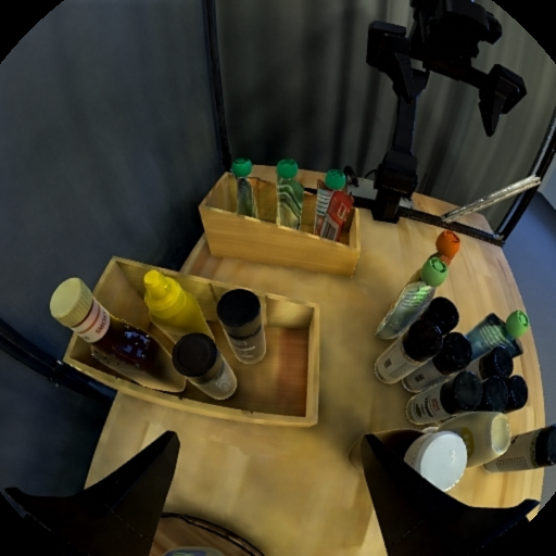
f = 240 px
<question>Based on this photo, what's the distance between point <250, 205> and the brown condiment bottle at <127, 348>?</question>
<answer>Just about 0.280 m.</answer>
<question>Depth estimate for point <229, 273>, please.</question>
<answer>0.415 m, roughly.</answer>
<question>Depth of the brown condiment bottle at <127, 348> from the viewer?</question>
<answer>Around 0.180 m.</answer>
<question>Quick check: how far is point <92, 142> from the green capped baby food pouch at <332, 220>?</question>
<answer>It comes to 0.485 m.</answer>
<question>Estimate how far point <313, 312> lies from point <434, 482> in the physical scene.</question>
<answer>About 0.235 m.</answer>
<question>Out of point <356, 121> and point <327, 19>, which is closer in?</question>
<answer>Should be point <327, 19>.</answer>
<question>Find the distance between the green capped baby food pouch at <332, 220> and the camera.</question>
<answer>The camera is 0.373 m from the green capped baby food pouch at <332, 220>.</answer>
